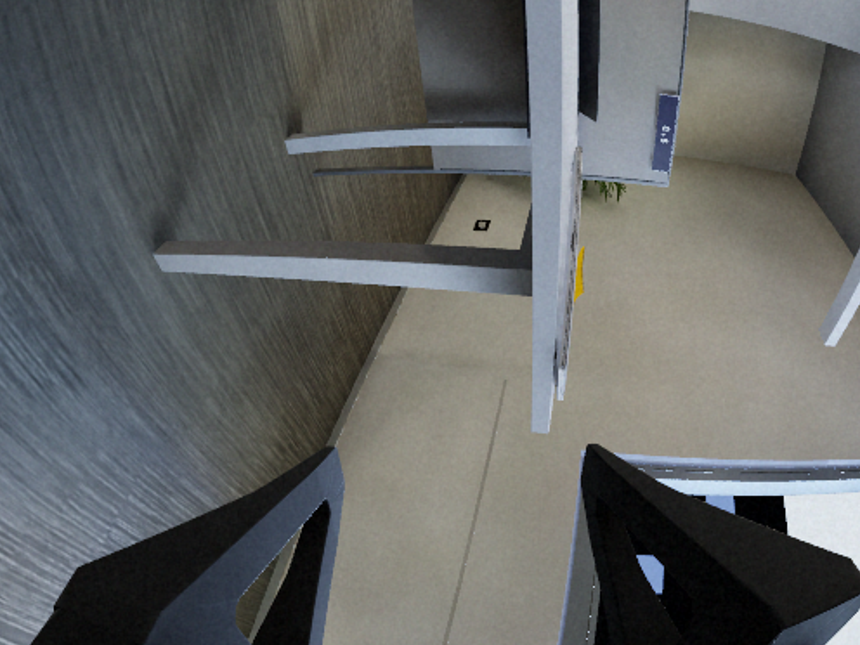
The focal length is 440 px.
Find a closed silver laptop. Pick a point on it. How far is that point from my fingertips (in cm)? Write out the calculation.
Where the fingertips would meet: at (461, 466), depth ≈ 11.2 cm
Closed silver laptop: at (571, 236), depth ≈ 53.2 cm
Ahead = object depth − fingertip depth = 53.2 − 11.2 = 42.0 cm
Right of the fingertips ≈ 11.0 cm
Down from the fingertips ≈ -13.9 cm
Straight-line distance = √(ahead² + right² + down²) = √(42.0² + 11.0² + (-13.9)²) = 45.6 cm
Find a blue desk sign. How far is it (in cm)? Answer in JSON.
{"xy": [659, 149], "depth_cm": 106.5}
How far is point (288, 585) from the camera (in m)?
0.081
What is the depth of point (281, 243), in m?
0.722
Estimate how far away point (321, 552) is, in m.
0.089
